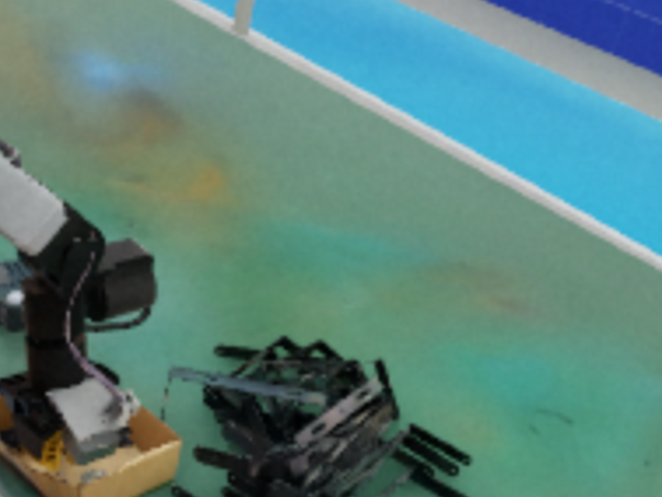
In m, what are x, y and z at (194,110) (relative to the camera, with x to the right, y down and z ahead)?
(-0.274, -0.277, 2.103)

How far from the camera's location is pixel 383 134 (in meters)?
2.22

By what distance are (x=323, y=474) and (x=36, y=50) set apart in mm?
1444

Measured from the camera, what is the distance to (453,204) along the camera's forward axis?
1.95 m

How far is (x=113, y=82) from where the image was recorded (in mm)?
2147

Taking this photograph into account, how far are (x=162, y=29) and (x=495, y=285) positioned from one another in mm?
1253

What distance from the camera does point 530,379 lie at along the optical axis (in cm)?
143.4

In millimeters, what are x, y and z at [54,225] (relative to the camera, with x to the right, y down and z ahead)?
(-238, -19, 897)

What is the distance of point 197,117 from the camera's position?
2072 mm

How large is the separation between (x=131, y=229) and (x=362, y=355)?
43.0cm

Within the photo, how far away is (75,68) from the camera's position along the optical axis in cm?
217.2

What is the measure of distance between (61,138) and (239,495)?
3.185 ft

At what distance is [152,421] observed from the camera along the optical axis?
109.8 centimetres

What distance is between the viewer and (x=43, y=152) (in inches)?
69.53

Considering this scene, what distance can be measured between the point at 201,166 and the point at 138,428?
820 millimetres

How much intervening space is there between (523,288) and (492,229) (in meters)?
0.22

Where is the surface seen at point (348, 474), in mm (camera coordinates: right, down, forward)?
(19, 238, 1078)

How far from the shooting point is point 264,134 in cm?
206.5
